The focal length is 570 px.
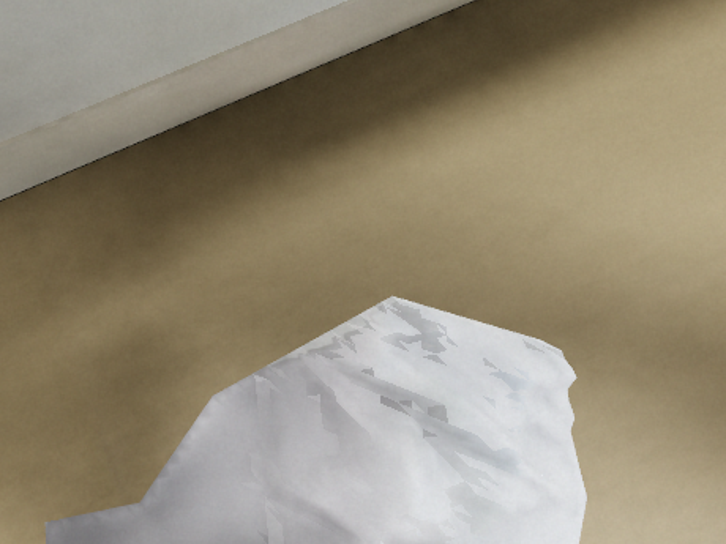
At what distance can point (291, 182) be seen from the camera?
1.305 ft

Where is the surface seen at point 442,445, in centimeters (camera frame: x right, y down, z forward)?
(1.1, 2.4, 7.8)

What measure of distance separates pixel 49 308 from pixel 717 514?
1.319ft

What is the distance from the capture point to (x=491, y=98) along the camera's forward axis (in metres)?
0.437

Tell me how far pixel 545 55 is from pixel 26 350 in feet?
1.378

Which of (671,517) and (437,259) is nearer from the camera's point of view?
(671,517)

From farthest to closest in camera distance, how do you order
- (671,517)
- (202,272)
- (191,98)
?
(191,98)
(202,272)
(671,517)

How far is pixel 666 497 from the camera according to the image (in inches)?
12.44

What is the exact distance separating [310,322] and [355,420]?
0.895 ft

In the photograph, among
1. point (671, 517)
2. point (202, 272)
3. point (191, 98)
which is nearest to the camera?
point (671, 517)

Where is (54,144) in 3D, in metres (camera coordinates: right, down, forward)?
(-0.210, -0.087, 0.369)

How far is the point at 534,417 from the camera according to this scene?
80 mm

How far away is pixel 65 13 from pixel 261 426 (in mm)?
64

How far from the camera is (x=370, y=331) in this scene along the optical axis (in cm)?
8.5

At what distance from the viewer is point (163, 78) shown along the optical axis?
0.086 m

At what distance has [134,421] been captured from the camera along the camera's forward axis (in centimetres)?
31.6

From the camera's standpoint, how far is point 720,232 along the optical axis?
39.3 cm

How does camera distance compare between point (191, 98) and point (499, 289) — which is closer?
point (499, 289)

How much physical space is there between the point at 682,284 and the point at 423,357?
1.129 ft

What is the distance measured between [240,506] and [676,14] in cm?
51.6

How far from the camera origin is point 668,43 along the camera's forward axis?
0.465 m

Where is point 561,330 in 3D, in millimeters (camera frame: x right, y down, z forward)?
(116, 36, 357)
